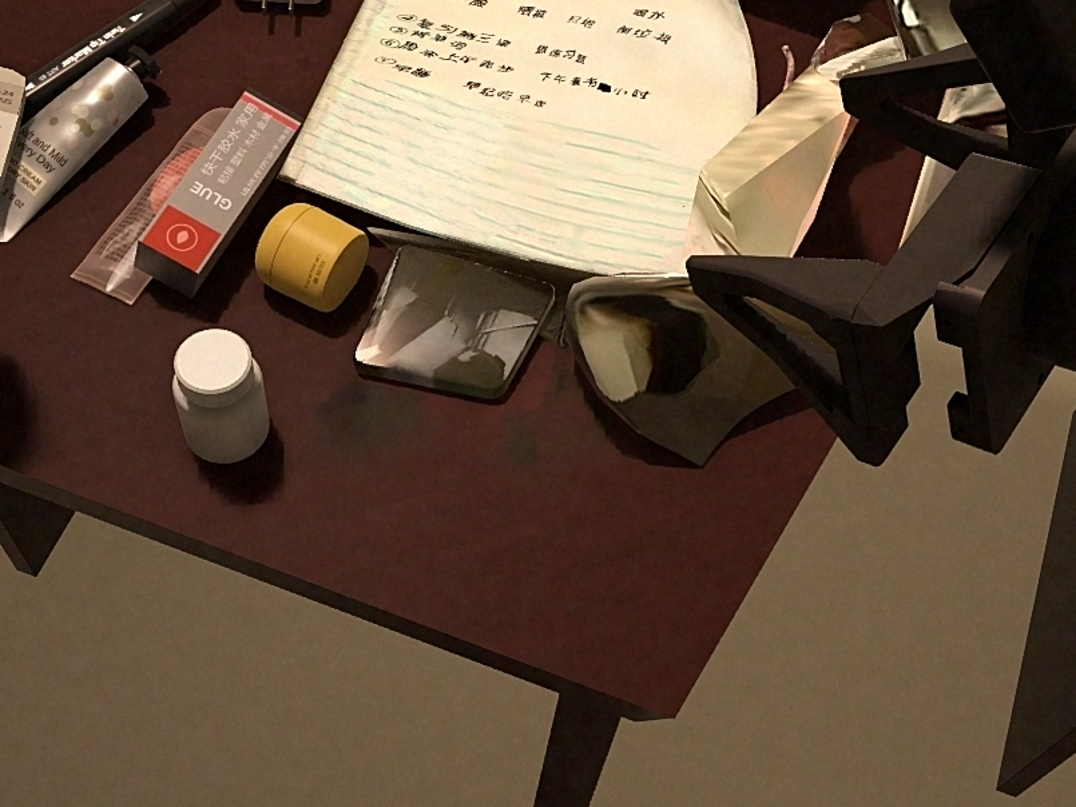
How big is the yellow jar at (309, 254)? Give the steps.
Actual span ≈ 4.8 cm
Edge pixels: (263, 232), (358, 279)
Span in the image = √((358 − 263)² + (279 − 232)²) = 106 px
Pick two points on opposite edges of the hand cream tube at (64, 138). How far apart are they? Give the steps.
Actual span ≈ 3.1 cm
Edge pixels: (38, 112), (87, 161)
Span in the image = √((87 − 38)² + (161 − 112)²) = 69 px
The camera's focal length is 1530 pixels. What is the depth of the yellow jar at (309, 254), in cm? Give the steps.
Depth = focal length × actual span ÷ span in the image = 1530 × 4.8 ÷ 106 = 69.3 cm
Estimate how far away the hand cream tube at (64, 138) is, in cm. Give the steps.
Depth = focal length × actual span ÷ span in the image = 1530 × 3.1 ÷ 69 = 68.7 cm
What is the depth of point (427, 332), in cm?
66.1
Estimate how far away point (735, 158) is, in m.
0.63
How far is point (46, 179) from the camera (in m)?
0.68
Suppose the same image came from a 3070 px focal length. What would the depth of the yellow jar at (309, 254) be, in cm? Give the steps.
Depth = focal length × actual span ÷ span in the image = 3070 × 4.8 ÷ 106 = 139.0 cm
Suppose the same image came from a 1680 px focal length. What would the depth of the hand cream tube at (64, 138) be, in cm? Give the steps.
Depth = focal length × actual span ÷ span in the image = 1680 × 3.1 ÷ 69 = 75.5 cm
